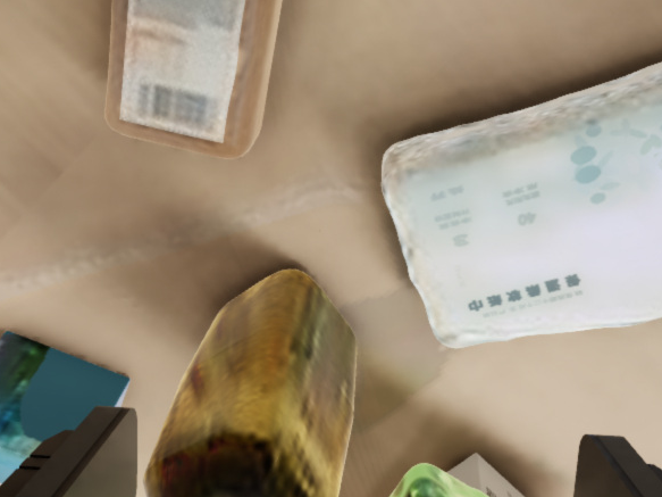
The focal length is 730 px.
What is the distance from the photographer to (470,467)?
38.8 centimetres

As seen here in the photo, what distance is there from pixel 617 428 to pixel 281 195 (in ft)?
0.697

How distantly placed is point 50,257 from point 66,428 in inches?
3.31

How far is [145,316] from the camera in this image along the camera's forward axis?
1.238 ft

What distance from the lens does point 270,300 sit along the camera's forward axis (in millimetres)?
323

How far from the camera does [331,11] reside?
0.984ft

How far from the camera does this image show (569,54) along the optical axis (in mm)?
298

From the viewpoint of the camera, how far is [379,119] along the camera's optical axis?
318 mm

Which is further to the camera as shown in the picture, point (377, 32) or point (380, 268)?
point (380, 268)

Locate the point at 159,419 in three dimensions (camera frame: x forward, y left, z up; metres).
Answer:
(0.407, 0.095, -0.095)

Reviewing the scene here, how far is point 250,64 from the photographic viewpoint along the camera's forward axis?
269 millimetres

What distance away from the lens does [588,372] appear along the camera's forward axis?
1.199 ft

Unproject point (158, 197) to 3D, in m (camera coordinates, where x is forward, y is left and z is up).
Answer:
(0.346, 0.082, 0.024)

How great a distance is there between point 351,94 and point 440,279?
88mm

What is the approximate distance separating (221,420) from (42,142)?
16.6 centimetres

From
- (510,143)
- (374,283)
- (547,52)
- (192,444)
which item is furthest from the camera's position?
(374,283)

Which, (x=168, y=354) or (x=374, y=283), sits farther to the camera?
(x=168, y=354)
